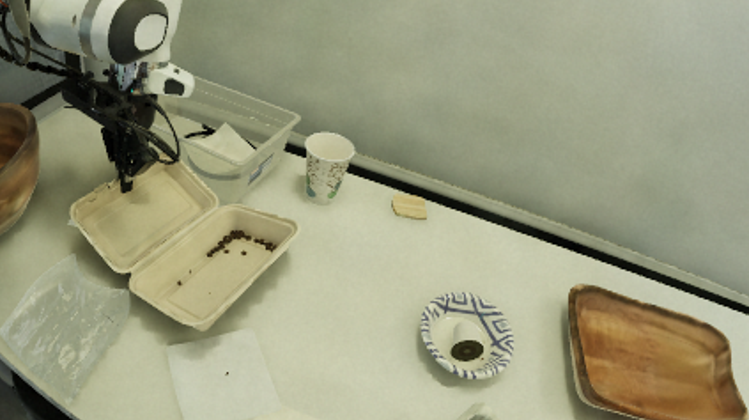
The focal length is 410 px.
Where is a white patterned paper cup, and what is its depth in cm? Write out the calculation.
Pixel: (321, 153)
Endpoints: (329, 133), (329, 203)
Span in the image = 203 − 133 = 70 px
Physical span ≈ 13.0 cm
Distance = focal length × physical span ÷ span in the image = 410 × 13.0 ÷ 70 = 76.1 cm
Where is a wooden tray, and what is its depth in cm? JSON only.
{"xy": [625, 360], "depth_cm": 55.4}
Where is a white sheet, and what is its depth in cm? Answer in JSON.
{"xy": [209, 376], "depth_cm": 46.3}
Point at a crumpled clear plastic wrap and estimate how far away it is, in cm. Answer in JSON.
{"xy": [82, 318], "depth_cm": 44.7}
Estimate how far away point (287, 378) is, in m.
0.485
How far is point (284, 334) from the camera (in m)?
0.537
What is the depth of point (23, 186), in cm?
51.8
